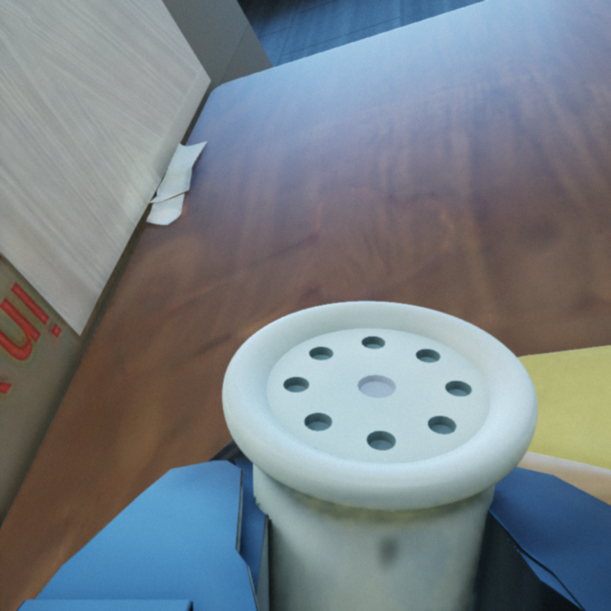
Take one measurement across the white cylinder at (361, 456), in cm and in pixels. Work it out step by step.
Real size ~ 2.3 cm
Endpoints: (246, 456), (524, 456)
Apparent size = 524 - 246 = 278 px
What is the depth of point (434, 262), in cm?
28.2
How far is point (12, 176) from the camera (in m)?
0.32
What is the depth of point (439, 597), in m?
0.07
